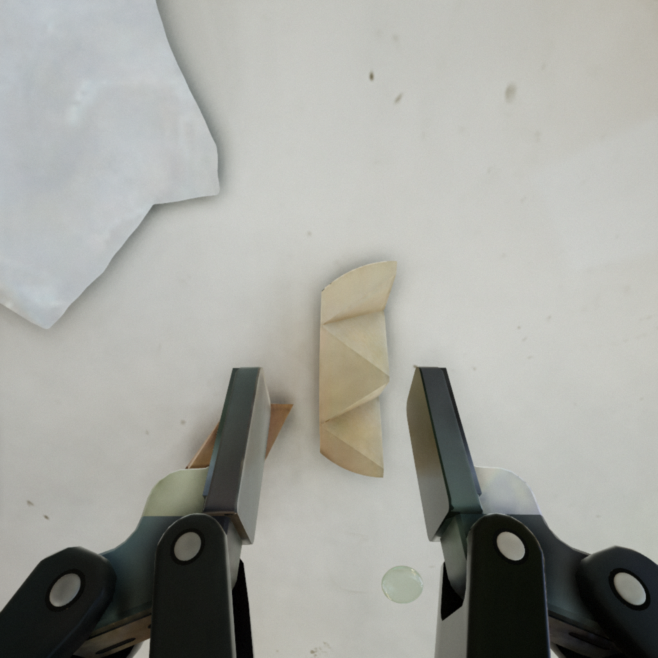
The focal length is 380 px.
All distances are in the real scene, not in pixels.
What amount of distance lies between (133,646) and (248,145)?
5.23 inches

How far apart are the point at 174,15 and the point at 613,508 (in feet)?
0.804

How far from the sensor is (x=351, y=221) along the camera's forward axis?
13.0 centimetres

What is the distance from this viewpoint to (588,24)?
4.43 inches

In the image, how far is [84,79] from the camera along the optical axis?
9.7cm

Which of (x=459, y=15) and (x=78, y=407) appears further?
(x=78, y=407)

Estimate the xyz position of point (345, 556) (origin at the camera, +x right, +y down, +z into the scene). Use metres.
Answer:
(0.007, 0.104, 0.171)

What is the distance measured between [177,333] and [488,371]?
0.393 feet

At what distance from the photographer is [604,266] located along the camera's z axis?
13.2cm

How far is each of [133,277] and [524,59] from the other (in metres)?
0.148

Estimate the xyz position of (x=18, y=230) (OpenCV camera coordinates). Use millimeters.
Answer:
(-88, -28, 107)

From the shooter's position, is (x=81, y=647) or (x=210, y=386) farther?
(x=210, y=386)

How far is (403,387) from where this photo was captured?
0.482 feet

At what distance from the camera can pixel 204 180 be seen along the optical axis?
4.83 inches

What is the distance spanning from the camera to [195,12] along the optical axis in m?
0.114

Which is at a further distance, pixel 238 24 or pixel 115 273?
pixel 115 273

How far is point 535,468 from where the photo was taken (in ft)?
0.511

